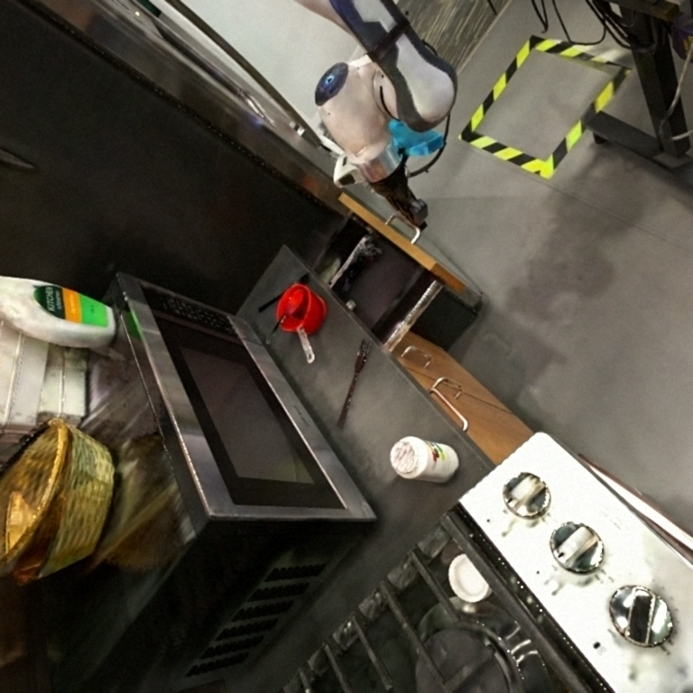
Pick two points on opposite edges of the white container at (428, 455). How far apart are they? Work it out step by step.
Real size ≈ 5.2 cm
Edge pixels: (419, 479), (429, 441)
Size in pixels = sqrt((429 - 419)^2 + (479 - 441)^2) = 39 px
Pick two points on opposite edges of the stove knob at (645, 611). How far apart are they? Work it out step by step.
Real size ≈ 5.0 cm
Edge pixels: (621, 636), (660, 597)
Size in pixels = sqrt((660 - 621)^2 + (636 - 597)^2) = 55 px
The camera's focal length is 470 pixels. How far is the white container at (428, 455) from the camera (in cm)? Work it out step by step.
Depth = focal length * real size / size in pixels = 470 * 5.2 / 39 = 62.7 cm
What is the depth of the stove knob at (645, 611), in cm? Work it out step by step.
Depth = focal length * real size / size in pixels = 470 * 5.0 / 55 = 42.7 cm
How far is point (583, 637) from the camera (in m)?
0.450
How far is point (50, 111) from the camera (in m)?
0.725
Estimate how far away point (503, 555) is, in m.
0.514
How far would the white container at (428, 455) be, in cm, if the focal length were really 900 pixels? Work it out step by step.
Depth = focal length * real size / size in pixels = 900 * 5.2 / 39 = 120.0 cm
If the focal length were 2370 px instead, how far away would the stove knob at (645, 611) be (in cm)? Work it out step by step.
Depth = focal length * real size / size in pixels = 2370 * 5.0 / 55 = 215.5 cm
